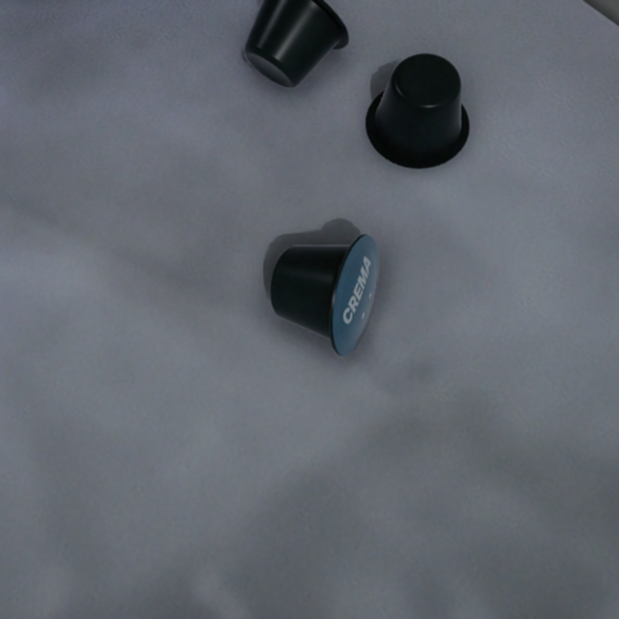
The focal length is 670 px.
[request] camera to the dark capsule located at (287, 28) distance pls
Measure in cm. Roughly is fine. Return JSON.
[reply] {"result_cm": 24}
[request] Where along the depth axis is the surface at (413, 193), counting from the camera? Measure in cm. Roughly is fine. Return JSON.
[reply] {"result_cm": 24}
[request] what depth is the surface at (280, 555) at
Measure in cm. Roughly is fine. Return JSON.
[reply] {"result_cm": 20}
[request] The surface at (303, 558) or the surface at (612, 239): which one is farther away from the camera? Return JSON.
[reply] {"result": "surface at (612, 239)"}
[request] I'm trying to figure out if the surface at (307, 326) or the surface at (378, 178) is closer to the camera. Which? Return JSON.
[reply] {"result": "surface at (307, 326)"}
